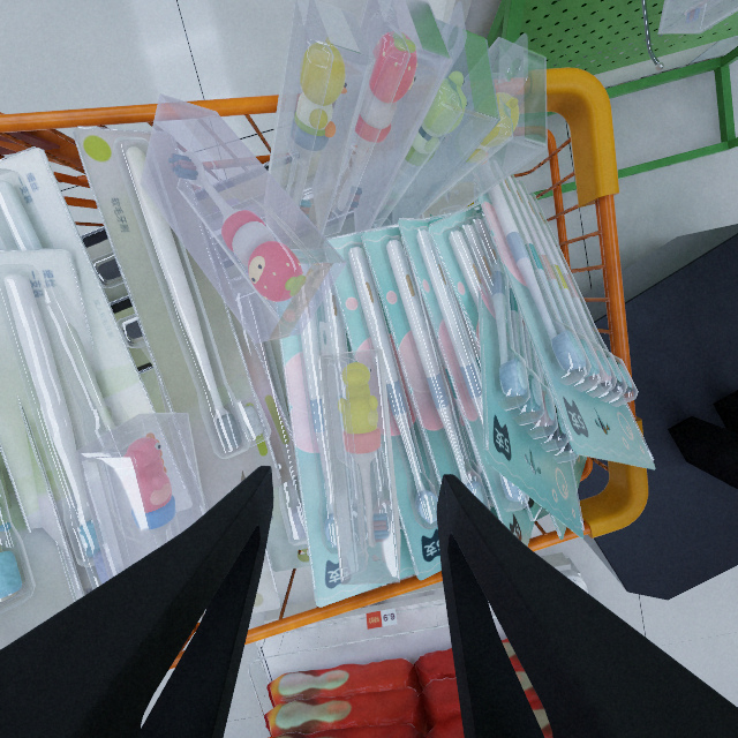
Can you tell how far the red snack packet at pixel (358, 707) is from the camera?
0.977 m
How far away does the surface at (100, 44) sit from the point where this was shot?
0.922 m
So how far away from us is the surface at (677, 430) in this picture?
0.757 m
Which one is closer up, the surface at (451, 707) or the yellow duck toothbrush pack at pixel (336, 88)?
the yellow duck toothbrush pack at pixel (336, 88)
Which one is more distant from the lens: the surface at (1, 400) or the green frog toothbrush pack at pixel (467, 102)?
the surface at (1, 400)
